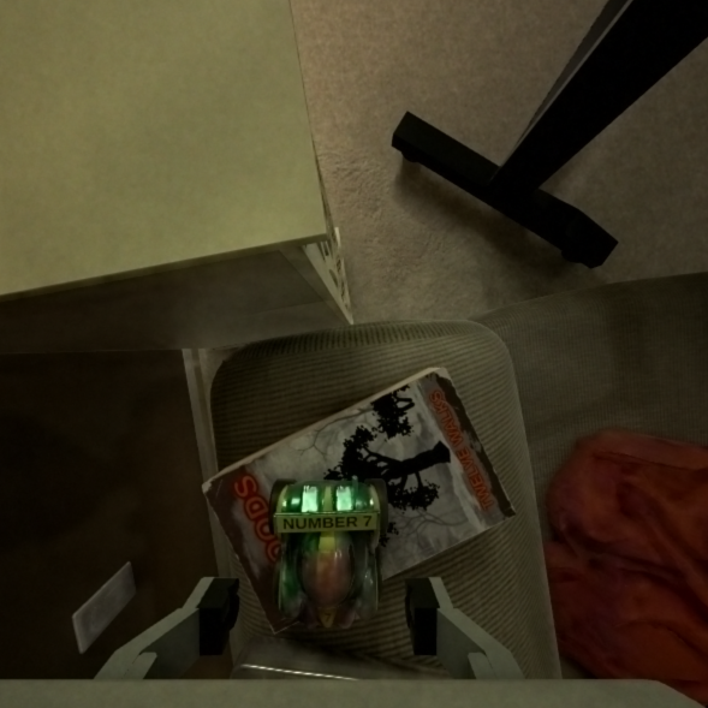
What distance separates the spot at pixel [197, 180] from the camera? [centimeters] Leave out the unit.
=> 14.2
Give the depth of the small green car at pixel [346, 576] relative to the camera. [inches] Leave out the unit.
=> 5.2
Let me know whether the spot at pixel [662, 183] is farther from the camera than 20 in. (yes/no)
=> yes
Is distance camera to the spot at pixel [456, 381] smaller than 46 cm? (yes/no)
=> yes
